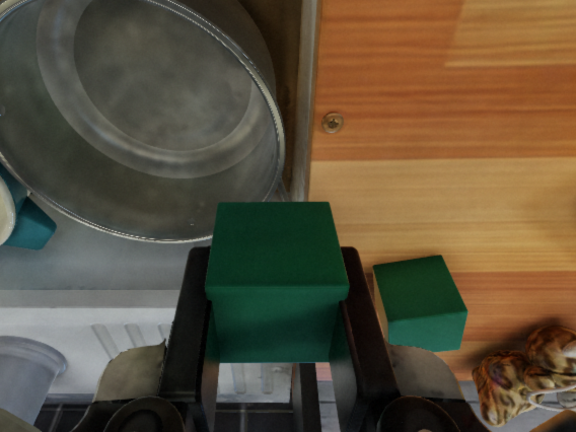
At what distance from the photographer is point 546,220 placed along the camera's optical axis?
0.152 metres

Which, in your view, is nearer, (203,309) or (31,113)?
(203,309)

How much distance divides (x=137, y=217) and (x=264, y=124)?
0.090m

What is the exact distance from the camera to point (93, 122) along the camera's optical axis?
0.692ft

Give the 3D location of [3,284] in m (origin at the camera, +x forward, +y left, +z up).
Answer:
(0.199, 0.165, -0.040)

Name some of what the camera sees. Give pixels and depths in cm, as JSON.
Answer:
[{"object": "leopard print toy", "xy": [562, 365], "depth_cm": 18.4}, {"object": "green cube", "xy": [423, 295], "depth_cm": 14.8}, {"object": "metal pot", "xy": [166, 139], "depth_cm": 22.4}]

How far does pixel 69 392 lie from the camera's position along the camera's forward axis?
0.243m

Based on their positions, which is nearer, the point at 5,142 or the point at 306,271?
the point at 306,271

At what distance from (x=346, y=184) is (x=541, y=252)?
0.313ft

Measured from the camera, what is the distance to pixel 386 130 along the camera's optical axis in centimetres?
12.2

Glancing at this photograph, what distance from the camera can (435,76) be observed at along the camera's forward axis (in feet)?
0.365

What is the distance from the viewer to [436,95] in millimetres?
115

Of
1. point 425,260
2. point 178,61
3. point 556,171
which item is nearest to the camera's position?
point 556,171

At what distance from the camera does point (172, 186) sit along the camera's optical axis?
227 mm

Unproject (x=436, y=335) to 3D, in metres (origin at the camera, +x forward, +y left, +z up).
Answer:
(0.150, -0.059, -0.048)

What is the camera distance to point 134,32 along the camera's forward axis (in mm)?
178

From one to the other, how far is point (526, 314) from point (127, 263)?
22.2cm

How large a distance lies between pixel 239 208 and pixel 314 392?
0.449 feet
